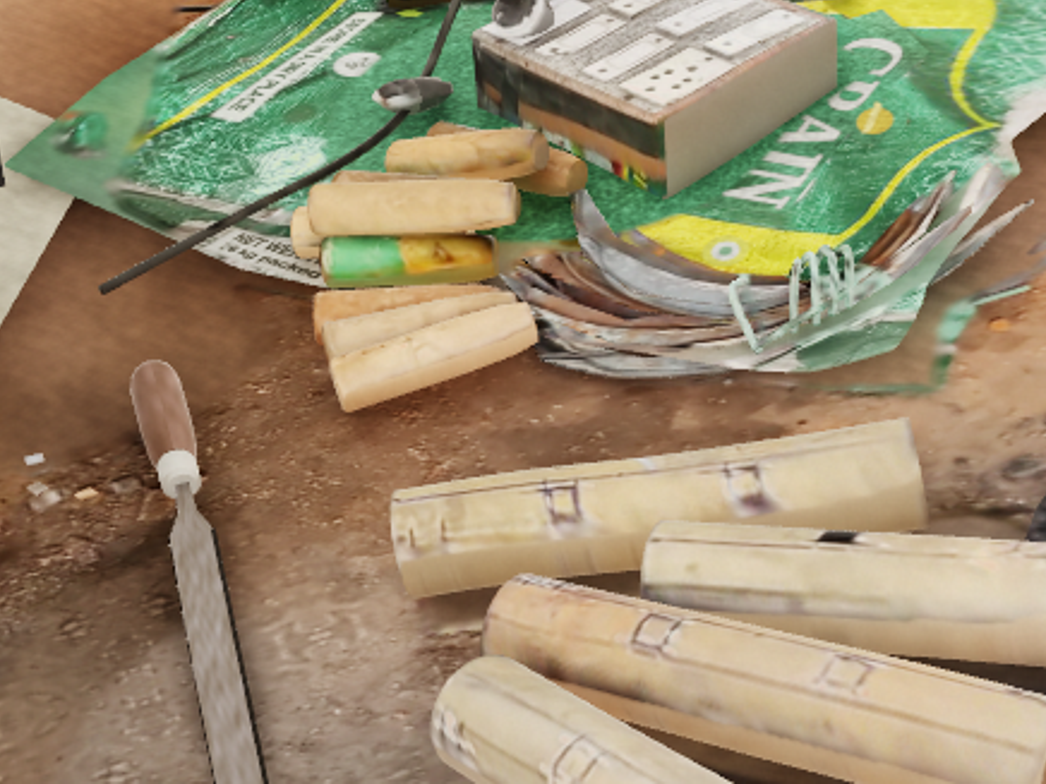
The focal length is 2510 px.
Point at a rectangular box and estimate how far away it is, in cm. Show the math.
Location: (718, 70)
Opposite edges: (491, 15), (786, 121)
Span in the image = √((786 − 491)² + (121 − 15)²) = 313 px
Physical span ≈ 20.1 cm
Depth = focal length × physical span ÷ span in the image = 2510 × 20.1 ÷ 313 = 161.2 cm
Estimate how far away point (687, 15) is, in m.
1.583
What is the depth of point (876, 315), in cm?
136.5
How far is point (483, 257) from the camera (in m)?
1.455
